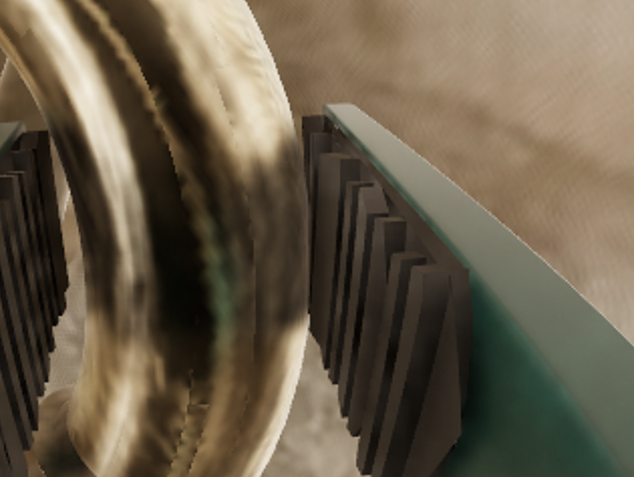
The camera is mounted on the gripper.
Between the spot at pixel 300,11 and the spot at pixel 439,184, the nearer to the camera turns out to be the spot at pixel 439,184.
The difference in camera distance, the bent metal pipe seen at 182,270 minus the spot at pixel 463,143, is -42 mm.
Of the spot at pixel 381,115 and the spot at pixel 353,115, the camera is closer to the spot at pixel 353,115.
